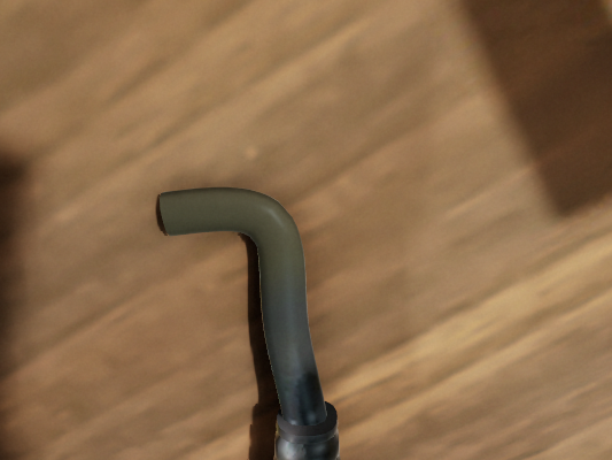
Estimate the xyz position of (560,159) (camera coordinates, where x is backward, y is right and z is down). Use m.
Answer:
(-0.087, 0.034, -0.009)

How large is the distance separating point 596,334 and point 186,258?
0.208ft

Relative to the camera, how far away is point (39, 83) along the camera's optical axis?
0.084 metres

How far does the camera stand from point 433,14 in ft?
0.257

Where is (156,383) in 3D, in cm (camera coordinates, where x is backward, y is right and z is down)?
(-10.8, -2.4, 2.5)

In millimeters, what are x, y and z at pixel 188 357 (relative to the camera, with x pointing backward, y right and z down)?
(-105, -18, 20)

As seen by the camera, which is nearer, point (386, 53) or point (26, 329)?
point (386, 53)

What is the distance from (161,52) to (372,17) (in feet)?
0.085

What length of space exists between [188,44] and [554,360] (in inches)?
2.85

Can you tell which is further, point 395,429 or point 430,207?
point 395,429

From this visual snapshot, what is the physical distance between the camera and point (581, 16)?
7.8 centimetres

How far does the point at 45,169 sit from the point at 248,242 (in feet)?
0.094

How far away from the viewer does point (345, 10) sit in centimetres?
7.8

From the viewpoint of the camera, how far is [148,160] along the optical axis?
0.290 ft

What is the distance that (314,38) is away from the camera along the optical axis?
80 millimetres

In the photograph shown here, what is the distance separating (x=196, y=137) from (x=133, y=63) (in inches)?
0.46

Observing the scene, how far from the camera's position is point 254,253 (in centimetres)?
9.5

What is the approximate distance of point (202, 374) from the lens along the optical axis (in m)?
0.106

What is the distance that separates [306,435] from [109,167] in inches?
1.85

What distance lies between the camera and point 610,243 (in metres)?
0.093
